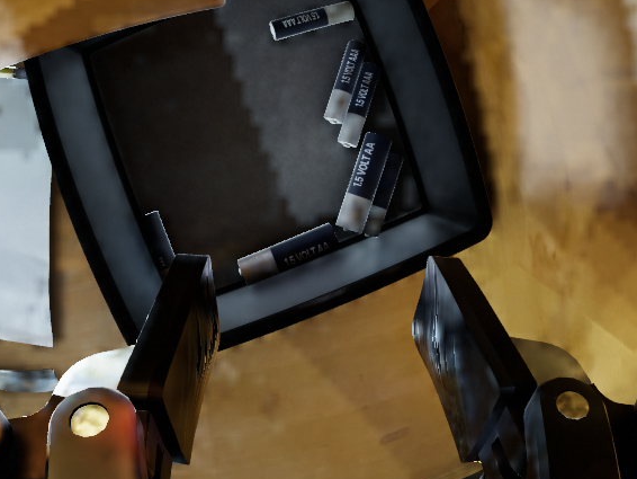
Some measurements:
how much further forward from the gripper tips to the thin battery seen at (154, 240)
Measure in centimetres. Roughly is fine. Number only. -> 9
Relative to the gripper, where exactly is the spot at pixel (265, 339): left/right, above/below, ahead/behind (centimetres)? Roughly is fine. -> 2 left, then 10 down, then 9 forward
Gripper needs to go left or right to reach the thick battery seen at (373, 162)? -> right
how much further forward from the gripper tips to the spot at pixel (340, 205)
Measure in centimetres. Roughly is fine. Number only. -> 12
